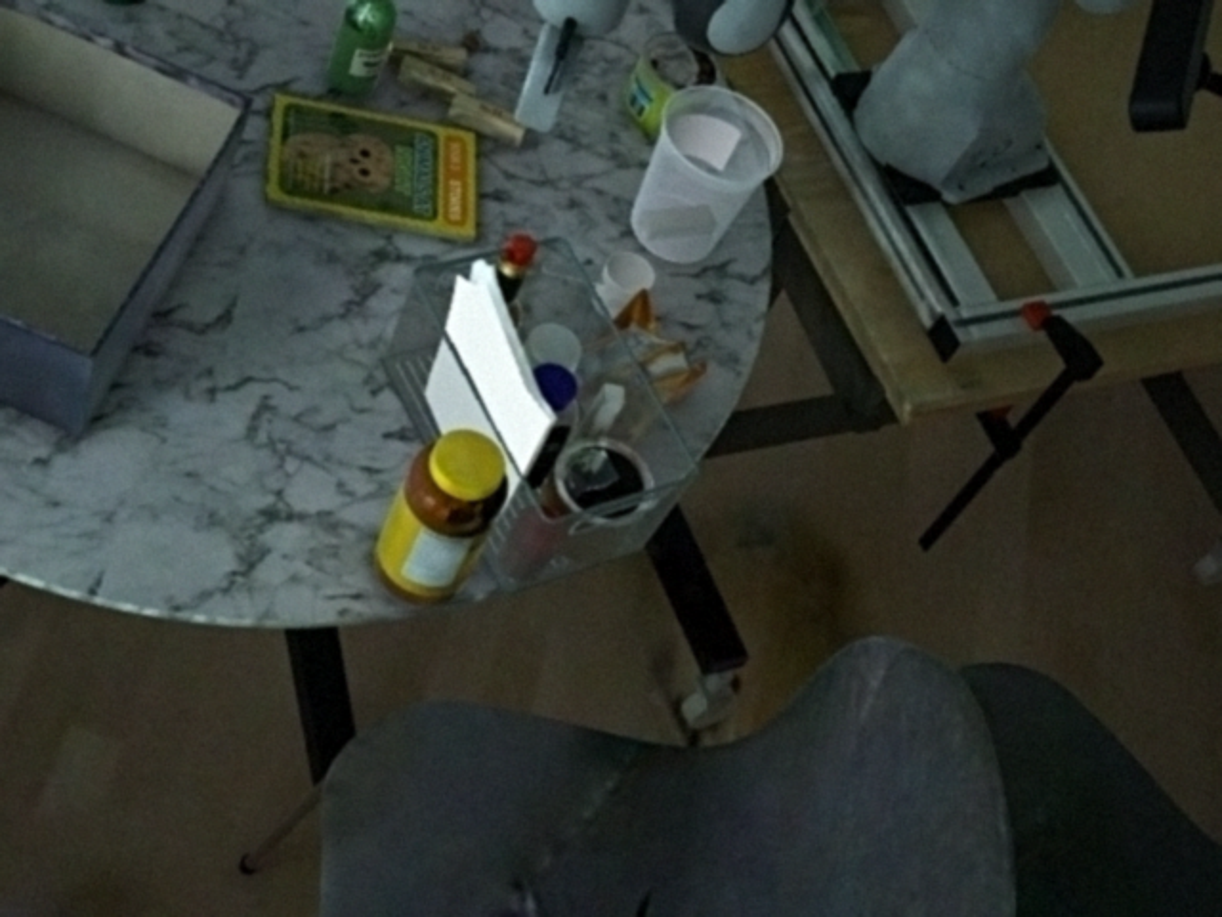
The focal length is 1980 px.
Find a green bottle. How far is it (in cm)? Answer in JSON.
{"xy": [346, 60], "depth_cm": 181.8}
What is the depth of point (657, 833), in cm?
185.5
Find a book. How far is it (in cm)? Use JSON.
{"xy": [375, 157], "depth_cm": 181.3}
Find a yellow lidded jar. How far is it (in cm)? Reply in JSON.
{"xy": [417, 537], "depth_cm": 149.8}
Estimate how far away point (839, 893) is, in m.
1.74
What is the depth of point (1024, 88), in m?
2.01
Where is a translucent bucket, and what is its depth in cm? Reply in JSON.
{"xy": [718, 125], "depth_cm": 185.0}
